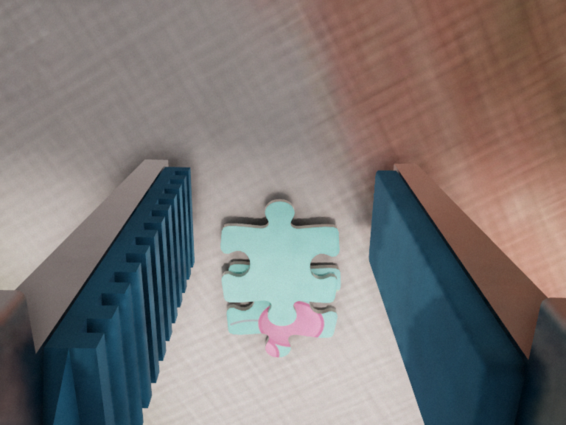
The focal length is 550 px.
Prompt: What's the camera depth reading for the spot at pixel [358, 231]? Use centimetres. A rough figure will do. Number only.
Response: 10

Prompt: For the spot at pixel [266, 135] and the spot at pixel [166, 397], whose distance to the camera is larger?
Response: spot at pixel [166, 397]

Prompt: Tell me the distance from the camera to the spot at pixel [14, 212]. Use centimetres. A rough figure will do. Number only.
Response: 10

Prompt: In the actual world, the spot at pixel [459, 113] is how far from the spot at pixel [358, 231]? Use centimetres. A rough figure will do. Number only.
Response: 3

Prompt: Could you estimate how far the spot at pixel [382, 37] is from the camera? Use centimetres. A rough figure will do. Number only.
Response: 9

